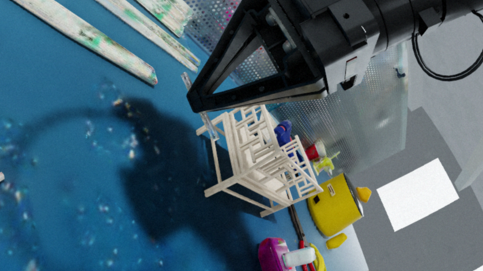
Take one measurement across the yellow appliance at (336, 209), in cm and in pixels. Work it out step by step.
Physical size ≈ 14.0 cm
Opposite edges: (322, 182), (345, 227)
Apparent size = sqrt((345 - 322)^2 + (227 - 182)^2) = 51 px
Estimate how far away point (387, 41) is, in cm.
11.4
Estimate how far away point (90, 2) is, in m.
0.223
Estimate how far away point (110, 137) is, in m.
0.195
